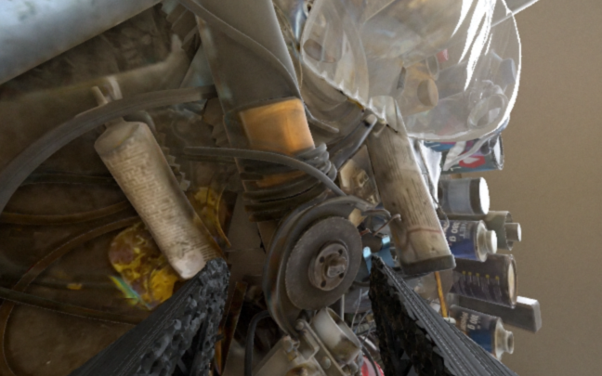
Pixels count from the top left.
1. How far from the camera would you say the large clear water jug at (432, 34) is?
~17.7 cm
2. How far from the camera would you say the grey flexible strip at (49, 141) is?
~13.6 cm
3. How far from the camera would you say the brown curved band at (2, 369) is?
~14.5 cm
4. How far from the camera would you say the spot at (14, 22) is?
~11.8 cm
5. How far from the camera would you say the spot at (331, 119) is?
~30.1 cm
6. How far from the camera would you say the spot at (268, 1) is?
~17.0 cm
